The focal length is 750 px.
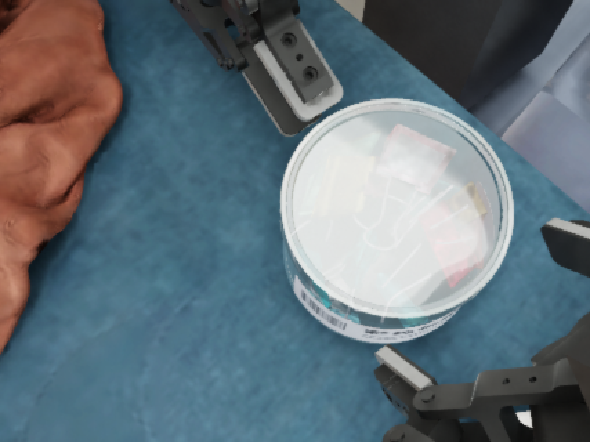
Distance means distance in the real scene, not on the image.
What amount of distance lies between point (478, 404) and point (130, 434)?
0.592 feet

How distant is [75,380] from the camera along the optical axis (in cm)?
36.2

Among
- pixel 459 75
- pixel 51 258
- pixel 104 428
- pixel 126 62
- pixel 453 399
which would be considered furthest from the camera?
pixel 459 75

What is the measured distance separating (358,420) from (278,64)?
0.172 metres

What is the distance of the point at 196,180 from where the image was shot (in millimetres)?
396

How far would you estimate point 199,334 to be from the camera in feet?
1.213

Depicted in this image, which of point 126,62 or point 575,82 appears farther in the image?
point 575,82

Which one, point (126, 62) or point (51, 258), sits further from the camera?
point (126, 62)

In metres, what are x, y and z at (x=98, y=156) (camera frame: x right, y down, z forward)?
(-0.105, -0.034, 0.400)

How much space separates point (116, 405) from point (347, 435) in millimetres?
112

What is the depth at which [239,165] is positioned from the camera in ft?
1.310

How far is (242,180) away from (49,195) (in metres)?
0.099

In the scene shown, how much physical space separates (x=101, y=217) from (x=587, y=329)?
24.5cm

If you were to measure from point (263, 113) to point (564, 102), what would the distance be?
296 mm

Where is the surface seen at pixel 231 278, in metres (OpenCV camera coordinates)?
(-0.032, 0.029, 0.379)

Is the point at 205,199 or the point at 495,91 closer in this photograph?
the point at 205,199

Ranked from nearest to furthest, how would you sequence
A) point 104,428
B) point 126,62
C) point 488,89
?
point 104,428, point 126,62, point 488,89

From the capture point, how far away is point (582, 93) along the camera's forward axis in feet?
1.911

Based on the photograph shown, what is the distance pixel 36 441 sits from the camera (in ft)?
1.158

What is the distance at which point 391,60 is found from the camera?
1.380ft

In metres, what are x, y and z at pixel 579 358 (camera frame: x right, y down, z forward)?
(0.059, 0.028, 0.153)

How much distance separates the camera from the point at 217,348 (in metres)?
0.368

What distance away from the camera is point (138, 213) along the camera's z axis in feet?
1.279
